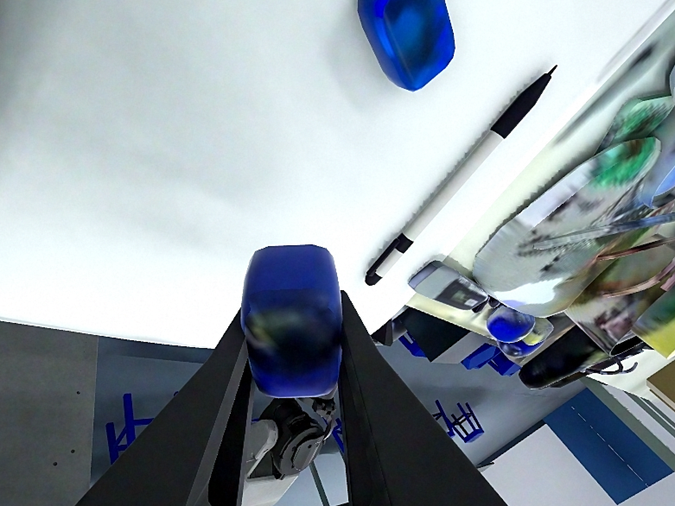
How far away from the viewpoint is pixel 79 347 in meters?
0.504

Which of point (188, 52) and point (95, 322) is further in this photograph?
point (95, 322)

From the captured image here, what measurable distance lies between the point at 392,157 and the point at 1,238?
17.4 cm

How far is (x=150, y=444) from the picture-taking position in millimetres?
67

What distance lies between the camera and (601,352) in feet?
1.476

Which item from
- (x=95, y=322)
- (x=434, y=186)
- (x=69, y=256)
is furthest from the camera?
(x=434, y=186)

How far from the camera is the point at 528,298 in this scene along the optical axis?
340mm

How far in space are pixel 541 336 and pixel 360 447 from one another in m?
0.351

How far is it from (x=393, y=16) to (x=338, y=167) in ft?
0.229

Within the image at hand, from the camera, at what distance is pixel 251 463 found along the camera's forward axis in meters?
0.416

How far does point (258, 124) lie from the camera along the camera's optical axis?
0.136 m

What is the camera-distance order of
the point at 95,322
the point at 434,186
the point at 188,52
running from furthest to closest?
the point at 434,186, the point at 95,322, the point at 188,52

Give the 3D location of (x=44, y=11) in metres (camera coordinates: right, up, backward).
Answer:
(-0.083, 0.068, -0.085)

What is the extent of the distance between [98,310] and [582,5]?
0.926 feet

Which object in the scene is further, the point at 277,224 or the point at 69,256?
the point at 277,224

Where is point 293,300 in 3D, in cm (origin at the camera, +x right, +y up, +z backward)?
(-1.3, -1.2, -9.4)

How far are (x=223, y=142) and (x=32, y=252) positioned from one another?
8.9 cm

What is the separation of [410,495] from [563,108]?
0.238 m

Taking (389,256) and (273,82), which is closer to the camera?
(273,82)

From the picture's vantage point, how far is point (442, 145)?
7.60 inches

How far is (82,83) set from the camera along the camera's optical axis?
0.327ft

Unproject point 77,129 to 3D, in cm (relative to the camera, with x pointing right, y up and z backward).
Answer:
(-8.9, 4.2, -10.7)

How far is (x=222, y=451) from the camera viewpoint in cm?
10.4
